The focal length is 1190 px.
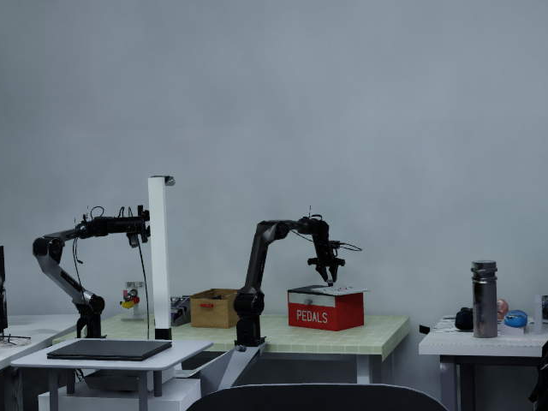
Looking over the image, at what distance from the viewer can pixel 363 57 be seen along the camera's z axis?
4546 mm

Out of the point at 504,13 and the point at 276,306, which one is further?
the point at 276,306

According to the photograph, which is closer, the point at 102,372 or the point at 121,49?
the point at 102,372

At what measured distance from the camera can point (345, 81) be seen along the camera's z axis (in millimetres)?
4574

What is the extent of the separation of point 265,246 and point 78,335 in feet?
2.424

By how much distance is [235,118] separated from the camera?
4.714m

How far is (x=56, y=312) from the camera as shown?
197.22 inches

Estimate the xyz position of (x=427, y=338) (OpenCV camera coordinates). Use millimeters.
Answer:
(522, 452, 4058)

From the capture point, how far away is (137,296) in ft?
15.602

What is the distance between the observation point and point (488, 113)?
442.4 centimetres

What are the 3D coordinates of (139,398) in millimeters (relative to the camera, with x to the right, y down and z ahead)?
(-403, 577, 3575)

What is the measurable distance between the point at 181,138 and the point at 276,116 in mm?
407

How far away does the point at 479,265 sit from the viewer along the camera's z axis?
13.142 feet

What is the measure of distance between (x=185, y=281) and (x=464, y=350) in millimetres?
1350

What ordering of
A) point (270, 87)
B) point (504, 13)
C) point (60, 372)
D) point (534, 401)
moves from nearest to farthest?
point (534, 401) → point (504, 13) → point (270, 87) → point (60, 372)

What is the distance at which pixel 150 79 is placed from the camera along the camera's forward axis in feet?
15.773

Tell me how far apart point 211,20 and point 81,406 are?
1715 millimetres
